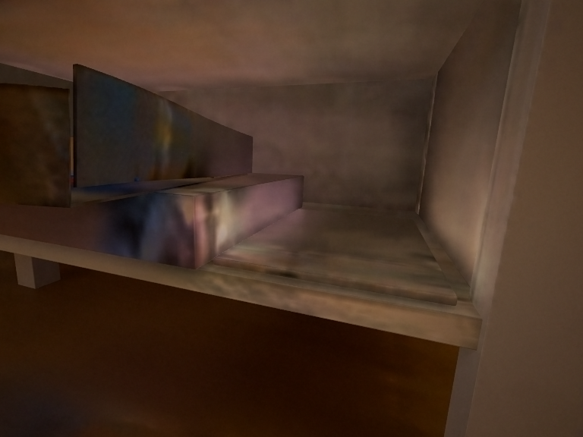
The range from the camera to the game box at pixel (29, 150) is 106 mm.
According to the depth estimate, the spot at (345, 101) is 445 mm from the camera.
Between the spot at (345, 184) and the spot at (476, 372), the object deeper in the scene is the spot at (345, 184).
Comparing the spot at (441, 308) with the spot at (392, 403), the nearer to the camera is the spot at (441, 308).
